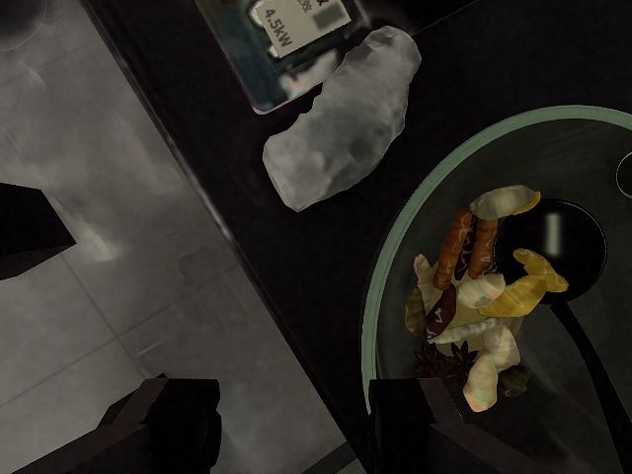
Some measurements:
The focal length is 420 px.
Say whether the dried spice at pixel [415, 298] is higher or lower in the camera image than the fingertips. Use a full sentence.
The dried spice at pixel [415, 298] is higher in the camera image.
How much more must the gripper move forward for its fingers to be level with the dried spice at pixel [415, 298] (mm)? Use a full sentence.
To be level with the dried spice at pixel [415, 298], the gripper must still advance 148 mm.
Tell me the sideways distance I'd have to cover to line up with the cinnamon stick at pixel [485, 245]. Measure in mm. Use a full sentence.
Seen from the wrist camera, the cinnamon stick at pixel [485, 245] is offset from the fingertips by 104 mm to the right.
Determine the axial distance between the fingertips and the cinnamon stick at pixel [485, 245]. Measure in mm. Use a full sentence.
Measured along the approach axis, the fingertips are short of the cinnamon stick at pixel [485, 245] by 159 mm.
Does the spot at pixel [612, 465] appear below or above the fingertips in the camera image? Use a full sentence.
In the camera image, the spot at pixel [612, 465] is below the fingertips.
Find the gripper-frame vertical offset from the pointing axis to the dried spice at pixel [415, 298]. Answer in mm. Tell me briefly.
It's 31 mm down in the gripper's frame.
